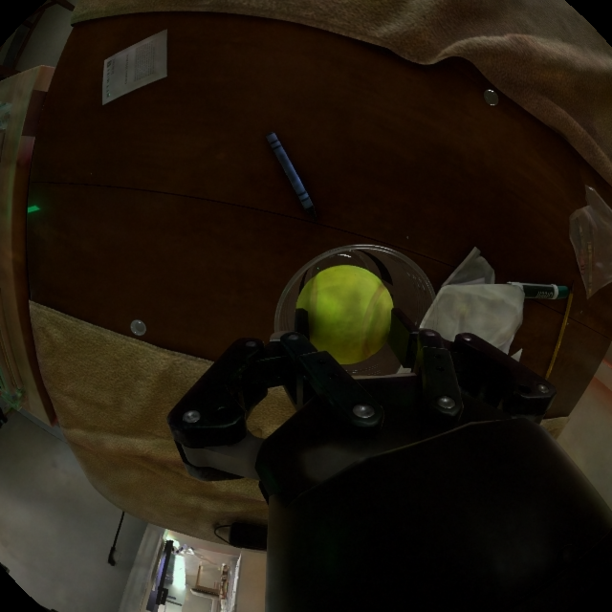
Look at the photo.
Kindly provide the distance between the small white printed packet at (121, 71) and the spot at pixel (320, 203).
Roughly 260 mm
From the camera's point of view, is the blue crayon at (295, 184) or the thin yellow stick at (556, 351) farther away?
The thin yellow stick
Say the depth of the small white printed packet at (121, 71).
Roughly 163 mm
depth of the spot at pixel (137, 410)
Roughly 303 mm
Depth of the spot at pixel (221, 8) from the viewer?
Roughly 145 mm
